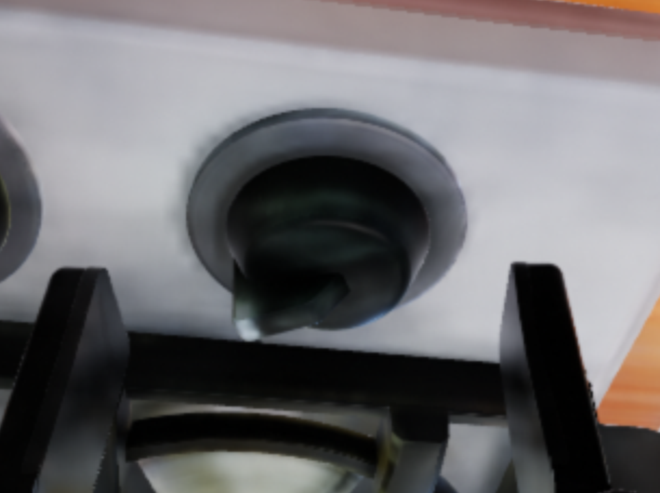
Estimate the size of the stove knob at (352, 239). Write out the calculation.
Actual span ≈ 3.4 cm
Opposite edges: (231, 254), (430, 231)
Span in pixels = √((430 - 231)² + (254 - 231)²) = 200 px
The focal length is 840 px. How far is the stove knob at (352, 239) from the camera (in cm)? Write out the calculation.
Distance = focal length · actual span / span in pixels = 840 · 3.4 / 200 = 14.3 cm
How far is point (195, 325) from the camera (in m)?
0.169
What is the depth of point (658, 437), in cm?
10.4
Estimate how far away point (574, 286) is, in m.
0.162
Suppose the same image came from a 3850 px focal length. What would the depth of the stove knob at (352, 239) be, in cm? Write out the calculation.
Distance = focal length · actual span / span in pixels = 3850 · 3.4 / 200 = 65.5 cm
